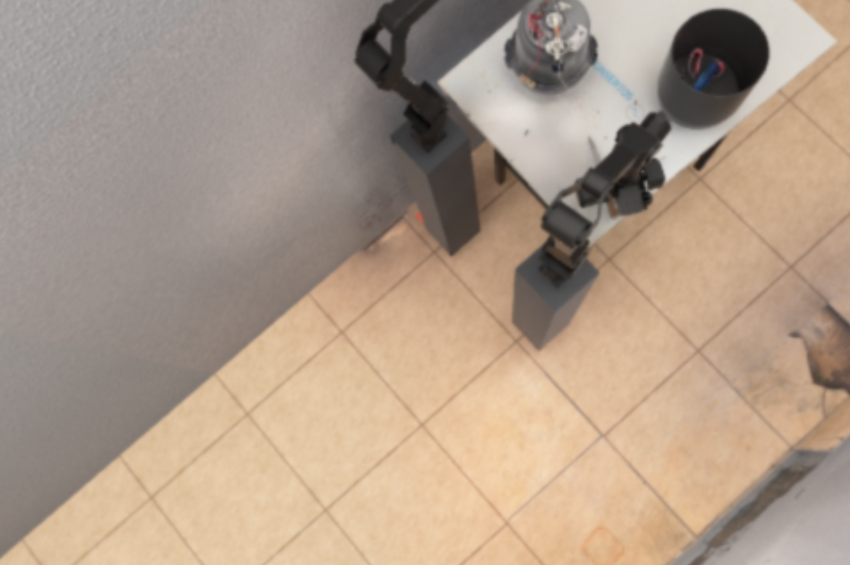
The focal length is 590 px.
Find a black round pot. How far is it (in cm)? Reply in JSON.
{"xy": [697, 109], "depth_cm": 131.5}
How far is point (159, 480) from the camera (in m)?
2.074
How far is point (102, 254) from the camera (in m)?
1.251
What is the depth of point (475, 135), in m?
2.082
